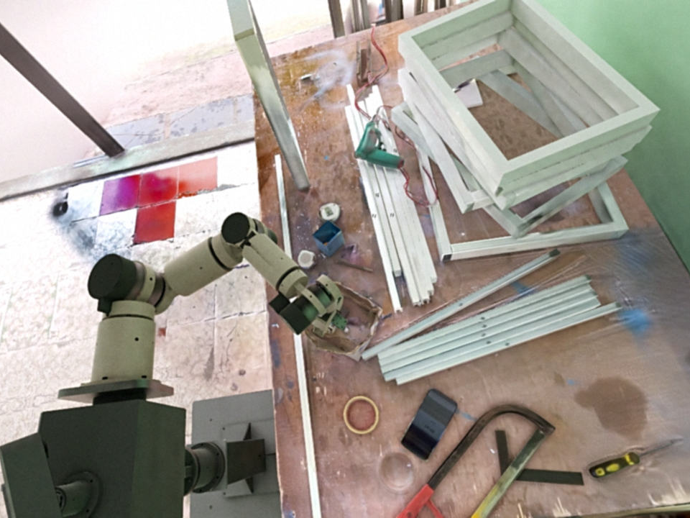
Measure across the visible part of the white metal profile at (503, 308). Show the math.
True size ~ 60.2 cm
Edges: (377, 356), (589, 277)
Size in pixels = sqrt((589 - 377)**2 + (356 - 277)**2) = 226 px
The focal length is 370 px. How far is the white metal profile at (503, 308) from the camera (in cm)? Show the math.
Depth = focal length * true size / size in pixels = 370 * 60.2 / 226 = 98.6 cm
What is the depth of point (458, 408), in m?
0.951
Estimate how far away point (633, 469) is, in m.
0.831
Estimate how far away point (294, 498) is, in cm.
94.4
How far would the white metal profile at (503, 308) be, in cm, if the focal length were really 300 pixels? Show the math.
Depth = focal length * true size / size in pixels = 300 * 60.2 / 226 = 79.9 cm
